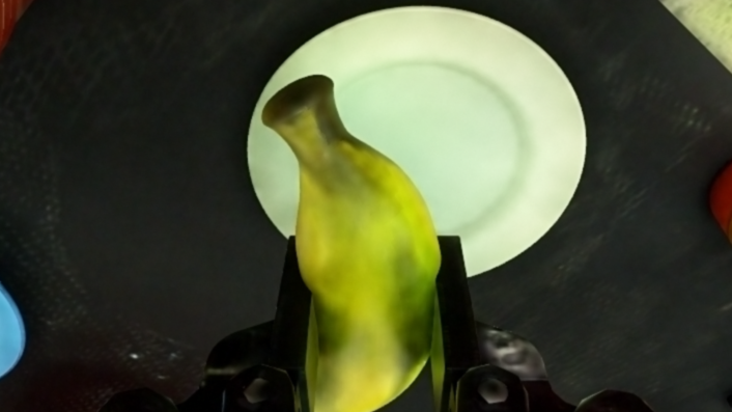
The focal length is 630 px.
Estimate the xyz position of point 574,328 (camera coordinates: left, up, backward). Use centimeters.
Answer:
(-7.9, -4.6, -23.8)

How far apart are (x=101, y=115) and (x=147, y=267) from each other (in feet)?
0.204

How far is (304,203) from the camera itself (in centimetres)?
12.0

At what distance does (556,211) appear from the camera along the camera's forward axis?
191 mm

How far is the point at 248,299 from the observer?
232 millimetres

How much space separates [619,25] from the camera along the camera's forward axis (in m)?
0.162

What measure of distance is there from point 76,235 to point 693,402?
9.99 inches

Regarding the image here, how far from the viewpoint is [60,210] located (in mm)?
207

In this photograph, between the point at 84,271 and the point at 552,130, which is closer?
the point at 552,130

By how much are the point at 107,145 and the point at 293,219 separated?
0.198 ft

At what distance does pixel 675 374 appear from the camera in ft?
0.833

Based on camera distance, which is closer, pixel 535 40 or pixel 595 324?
pixel 535 40

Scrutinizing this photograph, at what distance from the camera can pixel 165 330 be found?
0.245m

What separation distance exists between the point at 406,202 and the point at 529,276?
116mm

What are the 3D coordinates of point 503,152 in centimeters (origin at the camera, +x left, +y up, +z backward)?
(-4.1, 1.6, -18.5)

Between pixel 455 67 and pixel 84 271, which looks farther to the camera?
pixel 84 271

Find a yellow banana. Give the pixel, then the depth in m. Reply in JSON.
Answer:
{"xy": [346, 201], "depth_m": 0.114}

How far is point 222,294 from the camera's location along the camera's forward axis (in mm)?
231
